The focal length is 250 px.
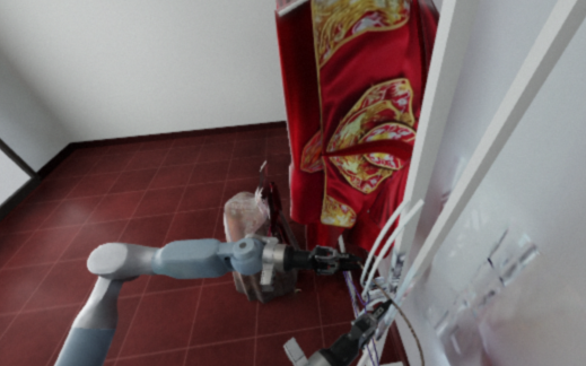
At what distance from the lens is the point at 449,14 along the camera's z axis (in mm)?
275

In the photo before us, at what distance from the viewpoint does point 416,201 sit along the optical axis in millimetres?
438

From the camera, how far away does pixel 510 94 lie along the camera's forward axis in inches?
10.64

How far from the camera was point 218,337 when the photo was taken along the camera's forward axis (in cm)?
151.6

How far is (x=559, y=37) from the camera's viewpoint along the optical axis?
0.733 feet

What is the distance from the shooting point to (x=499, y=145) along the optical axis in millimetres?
297

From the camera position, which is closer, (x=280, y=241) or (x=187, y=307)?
(x=280, y=241)

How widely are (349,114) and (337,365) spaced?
0.642 metres

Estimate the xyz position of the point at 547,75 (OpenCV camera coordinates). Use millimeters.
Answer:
(270, -114, 245)

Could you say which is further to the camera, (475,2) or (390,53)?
(390,53)

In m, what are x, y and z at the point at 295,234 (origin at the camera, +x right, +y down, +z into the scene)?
(0.034, 0.435, 2.055)

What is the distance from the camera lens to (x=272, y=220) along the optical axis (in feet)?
4.229

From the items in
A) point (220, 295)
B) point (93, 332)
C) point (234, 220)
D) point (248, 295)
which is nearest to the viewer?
point (93, 332)

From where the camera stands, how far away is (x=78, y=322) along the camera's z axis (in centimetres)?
64.1

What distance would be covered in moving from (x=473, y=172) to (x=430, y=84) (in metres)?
0.136

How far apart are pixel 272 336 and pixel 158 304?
830 millimetres

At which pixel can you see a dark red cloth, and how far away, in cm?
(276, 191), 149.4 cm

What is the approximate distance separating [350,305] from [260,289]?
0.585m

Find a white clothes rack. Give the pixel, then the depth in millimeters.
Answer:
[547,46], 231 millimeters
